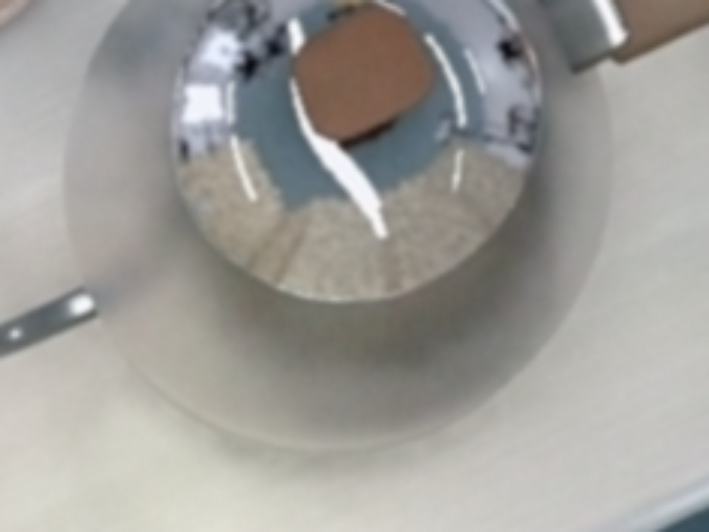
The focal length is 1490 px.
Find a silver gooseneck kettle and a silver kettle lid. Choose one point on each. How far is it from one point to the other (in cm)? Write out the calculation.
Silver gooseneck kettle: at (413, 380), depth ≈ 35.1 cm
Silver kettle lid: at (404, 55), depth ≈ 27.4 cm
Difference across the image ≈ 5.9 cm
Depth difference = 35.1 - 27.4 = 7.7 cm
Distance = √(difference across the image² + depth difference²) = √(5.9² + 7.7²) = 9.7 cm
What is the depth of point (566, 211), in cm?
33.4
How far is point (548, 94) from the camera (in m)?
0.32
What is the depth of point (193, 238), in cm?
32.2
